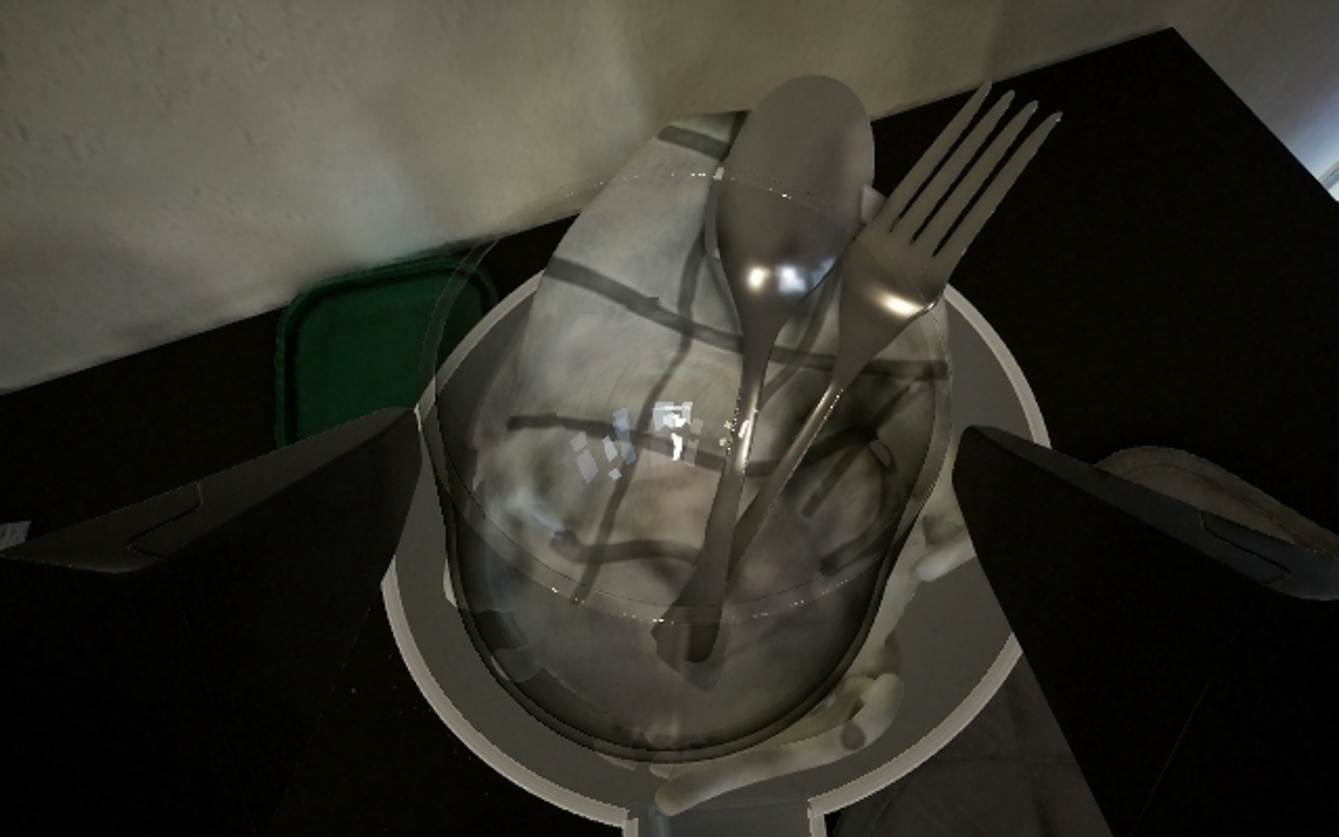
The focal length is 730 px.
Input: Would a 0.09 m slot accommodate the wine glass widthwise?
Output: yes
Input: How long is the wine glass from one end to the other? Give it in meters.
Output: 0.097 m
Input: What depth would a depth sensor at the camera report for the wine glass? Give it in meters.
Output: 0.181 m
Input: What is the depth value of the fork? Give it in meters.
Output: 0.155 m
